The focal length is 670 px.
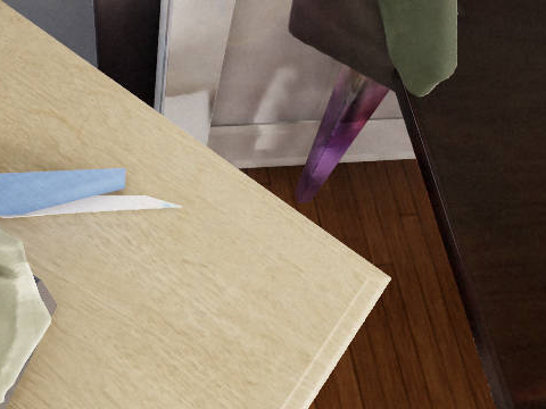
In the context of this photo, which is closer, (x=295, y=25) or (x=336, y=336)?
(x=336, y=336)

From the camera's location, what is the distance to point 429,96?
105.5cm

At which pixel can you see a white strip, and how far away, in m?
(87, 206), 0.715 m

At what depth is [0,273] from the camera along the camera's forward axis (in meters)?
0.378

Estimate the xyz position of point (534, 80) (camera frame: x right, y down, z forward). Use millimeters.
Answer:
(429, -205, 1114)

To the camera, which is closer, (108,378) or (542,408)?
(108,378)

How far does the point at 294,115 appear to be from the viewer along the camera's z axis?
1.673 m

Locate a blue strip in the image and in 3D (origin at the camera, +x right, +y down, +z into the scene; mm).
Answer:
(13, 192), at (-259, -12, 655)

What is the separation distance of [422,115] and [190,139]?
41.5cm

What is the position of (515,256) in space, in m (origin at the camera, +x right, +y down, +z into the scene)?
(0.342, 0.073, 0.954)

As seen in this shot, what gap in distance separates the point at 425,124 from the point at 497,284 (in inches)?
10.41

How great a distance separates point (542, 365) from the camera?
0.886 m

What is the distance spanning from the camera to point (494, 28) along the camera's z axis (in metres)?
1.149

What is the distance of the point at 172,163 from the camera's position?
0.765m

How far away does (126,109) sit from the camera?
2.574 feet

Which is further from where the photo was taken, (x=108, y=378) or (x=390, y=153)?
(x=390, y=153)

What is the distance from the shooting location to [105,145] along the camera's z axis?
75.6 centimetres

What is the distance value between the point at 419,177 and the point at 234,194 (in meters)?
1.241

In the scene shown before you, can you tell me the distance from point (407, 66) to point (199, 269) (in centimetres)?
47.1
